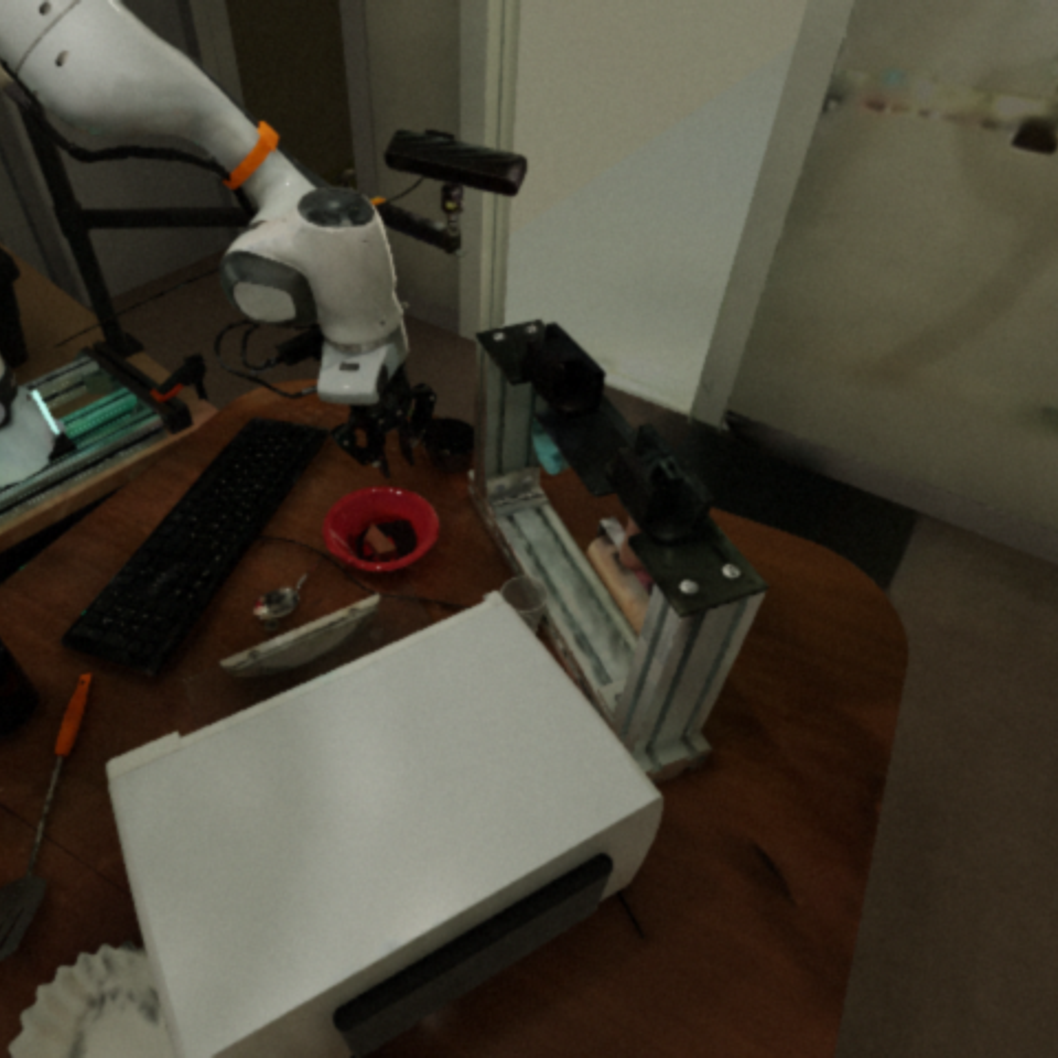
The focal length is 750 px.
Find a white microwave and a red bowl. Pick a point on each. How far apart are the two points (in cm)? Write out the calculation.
White microwave: pixel (404, 851), depth ~ 51.4 cm
Red bowl: pixel (347, 514), depth ~ 98.4 cm
Gap in the image plane ~ 25.6 cm
Depth gap = 98.4 - 51.4 = 47.0 cm
Total distance = sqrt(gap in the image plane**2 + depth gap**2) = sqrt(25.6**2 + 47.0**2) = 53.5 cm
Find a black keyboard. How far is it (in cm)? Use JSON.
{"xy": [219, 521], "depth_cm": 100.3}
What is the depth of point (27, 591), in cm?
95.5
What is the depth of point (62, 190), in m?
1.153
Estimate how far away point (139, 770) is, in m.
0.565
